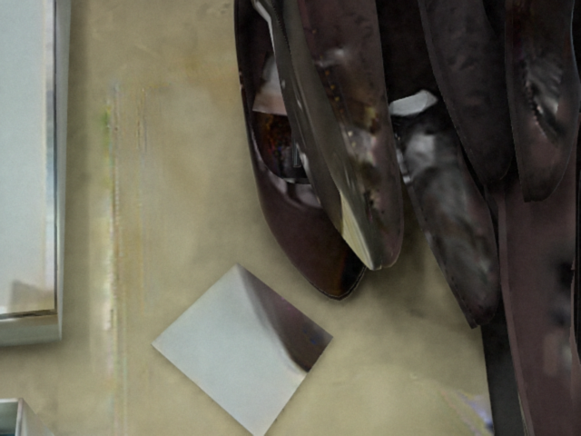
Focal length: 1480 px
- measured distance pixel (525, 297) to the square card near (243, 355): 180 millimetres.
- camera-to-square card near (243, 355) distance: 905 millimetres.
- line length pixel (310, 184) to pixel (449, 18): 138 millimetres.
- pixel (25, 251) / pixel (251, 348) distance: 150 millimetres.
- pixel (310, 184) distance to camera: 911 millimetres.
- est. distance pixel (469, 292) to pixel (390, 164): 85 millimetres.
